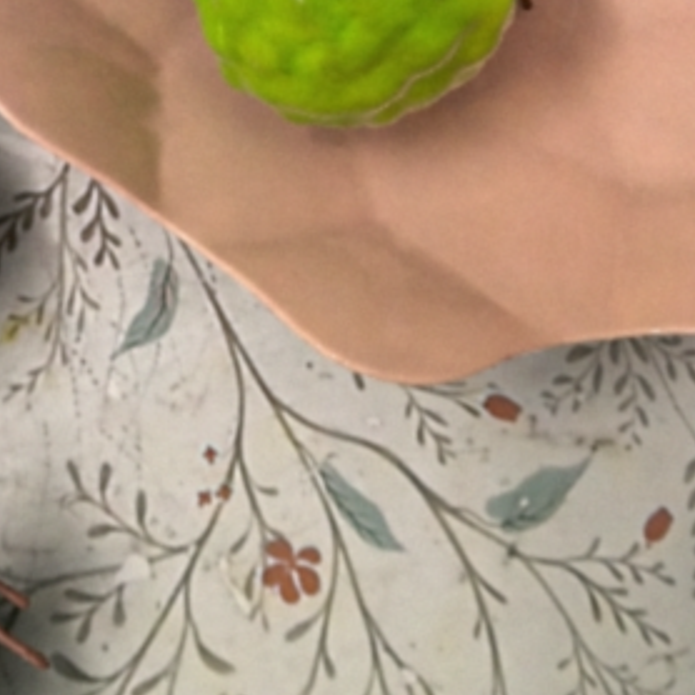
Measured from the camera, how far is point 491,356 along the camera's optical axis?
229mm

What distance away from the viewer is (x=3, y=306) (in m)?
0.27

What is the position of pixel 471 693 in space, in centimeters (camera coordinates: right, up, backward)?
(3.0, -8.5, -28.6)

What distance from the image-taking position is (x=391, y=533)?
28.6cm

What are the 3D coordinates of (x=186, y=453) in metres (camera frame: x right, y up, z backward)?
(-0.041, -0.026, -0.278)

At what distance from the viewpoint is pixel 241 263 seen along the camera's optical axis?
22.9 centimetres

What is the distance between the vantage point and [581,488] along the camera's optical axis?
297 mm

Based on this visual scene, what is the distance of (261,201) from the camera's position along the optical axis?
0.809 feet

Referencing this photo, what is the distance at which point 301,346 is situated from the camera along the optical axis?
0.939ft

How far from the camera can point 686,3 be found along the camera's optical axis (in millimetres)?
295

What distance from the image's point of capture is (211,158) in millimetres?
246
